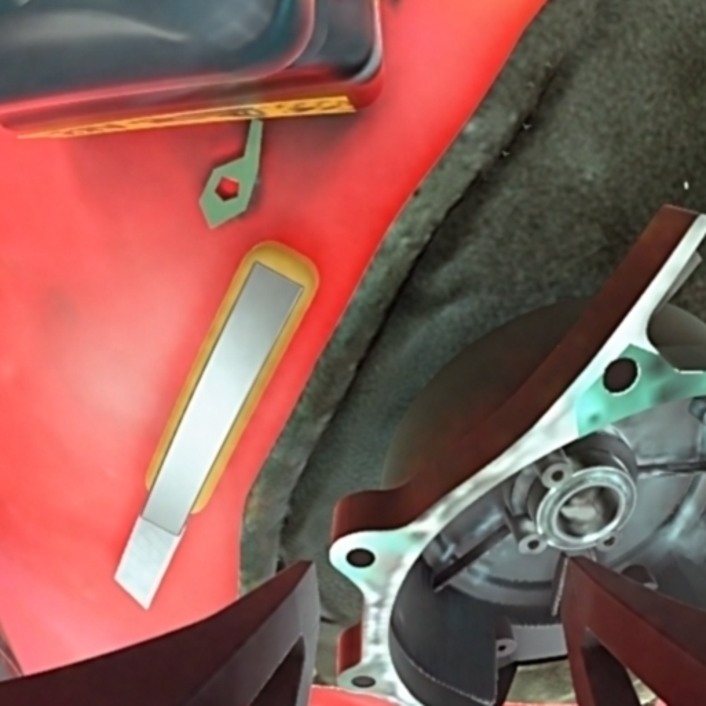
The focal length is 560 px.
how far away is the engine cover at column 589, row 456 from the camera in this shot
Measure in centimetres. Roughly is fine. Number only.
17
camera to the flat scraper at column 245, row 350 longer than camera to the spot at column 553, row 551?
no
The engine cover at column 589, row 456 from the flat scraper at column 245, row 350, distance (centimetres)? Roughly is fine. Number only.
12
